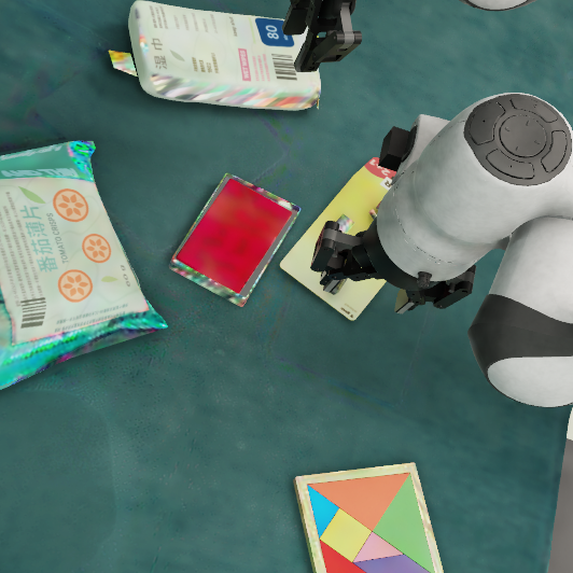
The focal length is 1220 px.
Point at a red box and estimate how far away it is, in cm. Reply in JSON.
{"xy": [232, 252], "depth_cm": 116.2}
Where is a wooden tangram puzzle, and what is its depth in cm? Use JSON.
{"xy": [411, 469], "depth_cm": 113.3}
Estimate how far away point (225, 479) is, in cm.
108.1
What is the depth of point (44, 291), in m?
1.060
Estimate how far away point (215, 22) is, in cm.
124.4
